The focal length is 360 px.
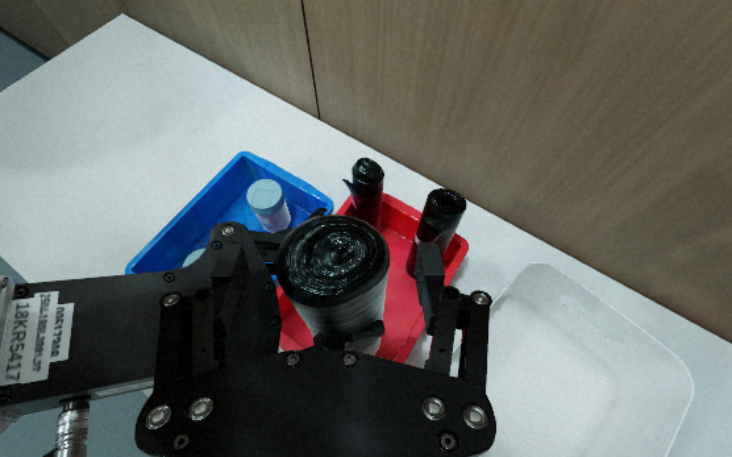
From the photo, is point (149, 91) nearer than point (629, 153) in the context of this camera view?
No

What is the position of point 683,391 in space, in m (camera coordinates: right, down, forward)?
(0.323, 0.166, 0.380)

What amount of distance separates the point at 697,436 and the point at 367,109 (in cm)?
61.3

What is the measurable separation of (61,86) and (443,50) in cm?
77.0

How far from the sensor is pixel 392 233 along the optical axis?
22.52 inches

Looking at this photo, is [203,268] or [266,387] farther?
[203,268]

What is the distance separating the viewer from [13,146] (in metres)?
0.646

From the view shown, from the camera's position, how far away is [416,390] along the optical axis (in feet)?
0.322

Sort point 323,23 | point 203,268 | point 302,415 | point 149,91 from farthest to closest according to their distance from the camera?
point 149,91 > point 323,23 > point 203,268 > point 302,415

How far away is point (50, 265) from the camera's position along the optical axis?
21.54 inches

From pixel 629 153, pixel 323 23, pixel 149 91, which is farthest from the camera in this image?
pixel 149 91

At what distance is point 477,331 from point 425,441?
0.131ft

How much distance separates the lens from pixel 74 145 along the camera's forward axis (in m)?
0.648

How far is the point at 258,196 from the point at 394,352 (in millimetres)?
284

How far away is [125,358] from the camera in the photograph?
135mm

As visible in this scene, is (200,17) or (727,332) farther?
(200,17)

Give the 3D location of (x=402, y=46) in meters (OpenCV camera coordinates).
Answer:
(0.045, -0.225, 0.446)

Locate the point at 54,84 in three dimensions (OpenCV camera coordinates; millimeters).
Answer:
(-632, -291, 715)

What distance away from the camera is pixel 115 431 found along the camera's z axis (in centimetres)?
101.6

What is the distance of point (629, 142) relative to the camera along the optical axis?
1.236 ft

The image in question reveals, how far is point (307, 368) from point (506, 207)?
527mm

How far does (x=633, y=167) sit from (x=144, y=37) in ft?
3.076

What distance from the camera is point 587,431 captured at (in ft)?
1.490
